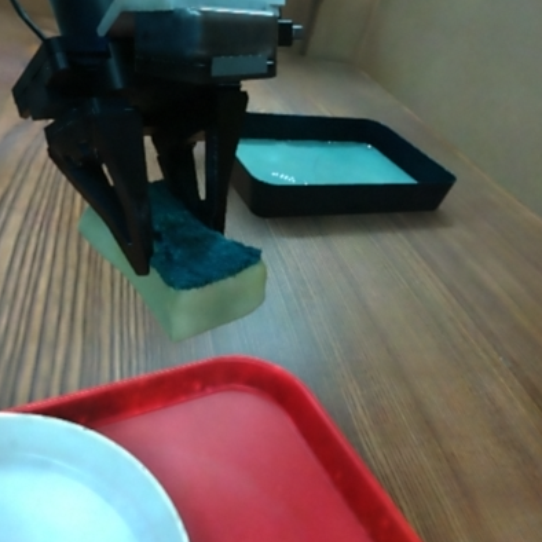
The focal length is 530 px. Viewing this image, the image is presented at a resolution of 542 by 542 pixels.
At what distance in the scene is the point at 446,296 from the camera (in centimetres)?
49.2

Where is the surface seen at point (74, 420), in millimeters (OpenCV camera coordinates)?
(-107, 81, 297)

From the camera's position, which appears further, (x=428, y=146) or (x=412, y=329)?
(x=428, y=146)

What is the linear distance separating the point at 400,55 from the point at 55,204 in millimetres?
783

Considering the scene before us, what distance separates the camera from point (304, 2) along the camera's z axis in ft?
3.54

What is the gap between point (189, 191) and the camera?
0.929 feet

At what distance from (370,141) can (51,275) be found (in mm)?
494

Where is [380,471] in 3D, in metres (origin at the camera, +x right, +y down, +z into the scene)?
(0.064, 0.117, 0.325)

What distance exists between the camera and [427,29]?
0.93m

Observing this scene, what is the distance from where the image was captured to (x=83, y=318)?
1.213 feet

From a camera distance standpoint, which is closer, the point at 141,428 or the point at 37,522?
the point at 37,522

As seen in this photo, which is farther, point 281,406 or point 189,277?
point 281,406

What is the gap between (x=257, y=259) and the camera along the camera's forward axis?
0.25 meters

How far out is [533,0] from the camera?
706 mm

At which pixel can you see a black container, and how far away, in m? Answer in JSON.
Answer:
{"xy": [328, 172], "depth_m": 0.637}

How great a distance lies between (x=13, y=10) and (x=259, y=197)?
0.76m

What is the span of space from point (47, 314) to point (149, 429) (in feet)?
0.39

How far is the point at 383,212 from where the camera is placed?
595 mm
